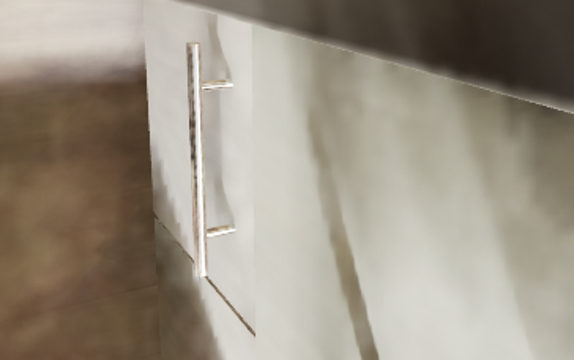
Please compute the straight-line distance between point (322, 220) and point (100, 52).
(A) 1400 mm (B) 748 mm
(B)
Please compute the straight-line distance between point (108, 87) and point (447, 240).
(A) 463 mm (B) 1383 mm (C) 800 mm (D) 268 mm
(C)
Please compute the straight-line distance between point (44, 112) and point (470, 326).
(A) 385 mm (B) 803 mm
(B)
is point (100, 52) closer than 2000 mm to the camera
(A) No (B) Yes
(B)
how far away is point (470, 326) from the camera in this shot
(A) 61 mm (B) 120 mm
(B)
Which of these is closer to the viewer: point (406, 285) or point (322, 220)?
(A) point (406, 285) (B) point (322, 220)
(A)
